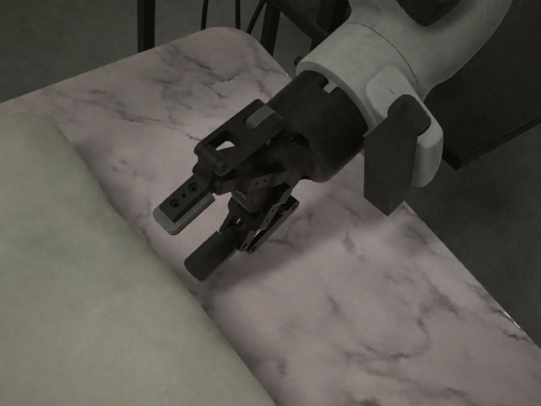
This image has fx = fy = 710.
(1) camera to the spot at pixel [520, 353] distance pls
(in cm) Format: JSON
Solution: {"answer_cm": 57.8}
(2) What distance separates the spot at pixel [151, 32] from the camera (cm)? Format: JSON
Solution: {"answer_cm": 140.1}
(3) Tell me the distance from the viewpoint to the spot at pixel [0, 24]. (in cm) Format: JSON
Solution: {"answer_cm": 187.1}
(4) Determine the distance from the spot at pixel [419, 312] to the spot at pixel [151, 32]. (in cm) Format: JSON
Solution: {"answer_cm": 98.6}
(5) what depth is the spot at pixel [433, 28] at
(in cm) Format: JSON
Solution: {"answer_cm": 51.6}
